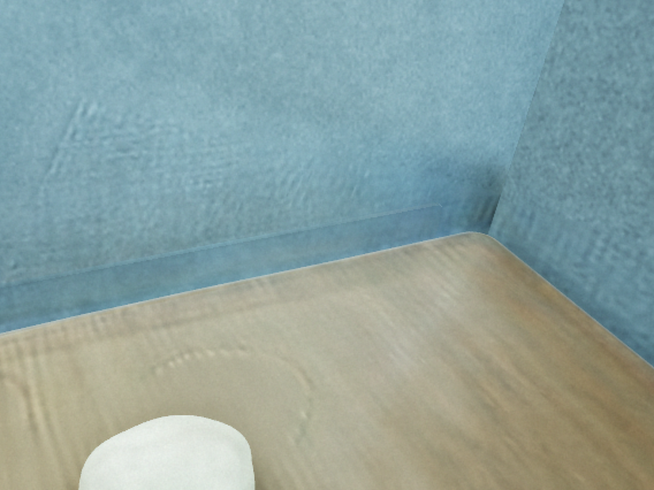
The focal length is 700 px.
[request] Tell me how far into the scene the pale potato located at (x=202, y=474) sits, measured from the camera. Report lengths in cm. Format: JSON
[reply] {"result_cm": 18.1}
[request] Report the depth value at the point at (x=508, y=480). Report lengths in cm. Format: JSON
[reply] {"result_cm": 23.7}
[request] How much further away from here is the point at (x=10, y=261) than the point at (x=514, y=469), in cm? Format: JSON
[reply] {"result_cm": 8.6}
